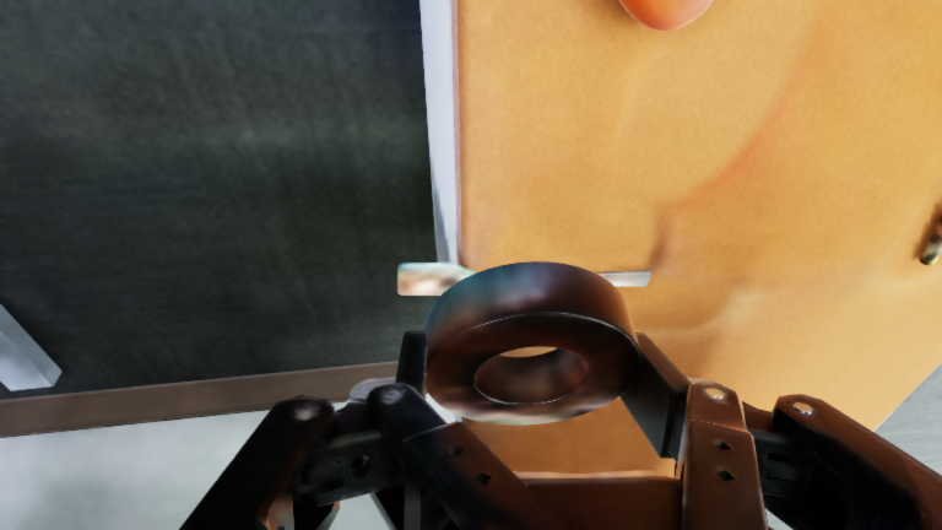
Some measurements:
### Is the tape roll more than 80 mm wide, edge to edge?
No.

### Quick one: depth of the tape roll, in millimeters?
132

